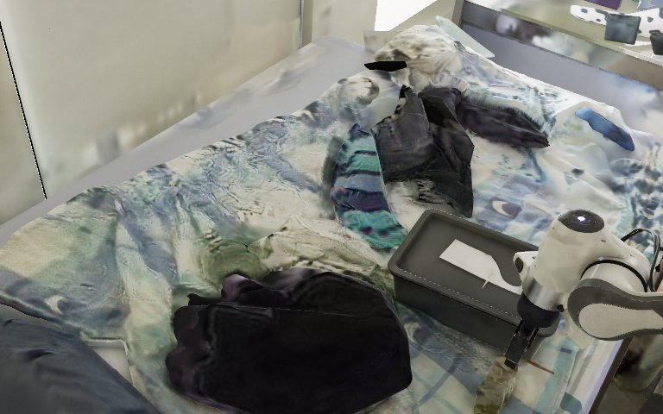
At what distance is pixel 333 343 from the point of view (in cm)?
130.0

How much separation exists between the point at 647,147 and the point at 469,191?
2.143 feet

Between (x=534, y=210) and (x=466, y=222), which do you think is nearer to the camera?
(x=466, y=222)

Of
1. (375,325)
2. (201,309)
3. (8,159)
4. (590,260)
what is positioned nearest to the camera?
(590,260)

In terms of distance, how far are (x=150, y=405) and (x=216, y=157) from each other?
72.2 cm

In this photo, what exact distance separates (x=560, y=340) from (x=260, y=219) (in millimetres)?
753

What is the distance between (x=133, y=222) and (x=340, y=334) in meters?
0.606

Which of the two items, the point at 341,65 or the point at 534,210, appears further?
the point at 341,65

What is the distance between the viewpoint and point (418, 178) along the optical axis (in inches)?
73.60

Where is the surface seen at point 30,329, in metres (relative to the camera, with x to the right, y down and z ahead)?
(-0.601, 0.246, 1.369)

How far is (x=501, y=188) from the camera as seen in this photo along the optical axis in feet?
6.277

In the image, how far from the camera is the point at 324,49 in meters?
2.509

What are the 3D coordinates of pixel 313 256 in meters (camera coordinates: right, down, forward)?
(-0.040, 0.112, 1.541)

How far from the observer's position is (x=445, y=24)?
2.422 m

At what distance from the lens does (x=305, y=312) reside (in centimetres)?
134.2

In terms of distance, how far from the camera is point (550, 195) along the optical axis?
1878mm

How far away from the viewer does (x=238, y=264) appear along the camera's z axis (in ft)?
5.120
